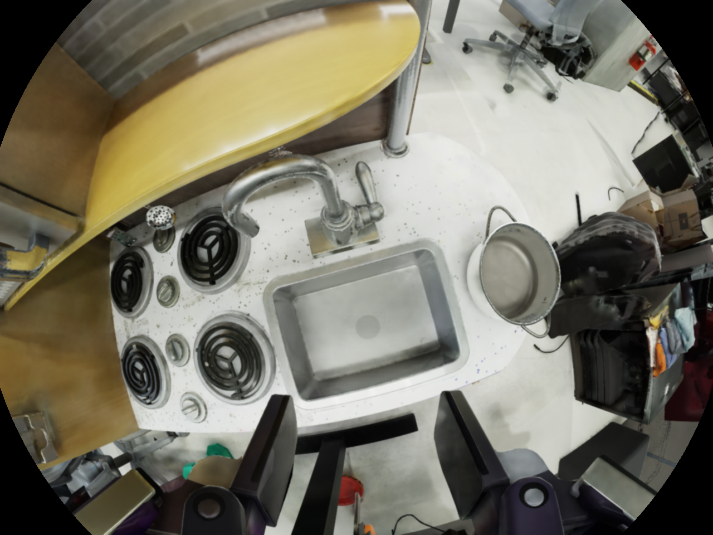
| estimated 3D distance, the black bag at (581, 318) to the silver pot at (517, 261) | 700 mm. |
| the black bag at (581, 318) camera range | 678 mm. |
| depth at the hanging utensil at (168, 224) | 299 mm. |
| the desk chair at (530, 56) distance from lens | 916 mm. |
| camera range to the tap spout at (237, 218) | 187 mm. |
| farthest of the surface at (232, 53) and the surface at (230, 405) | The surface at (230, 405). |
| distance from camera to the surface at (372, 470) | 791 mm. |
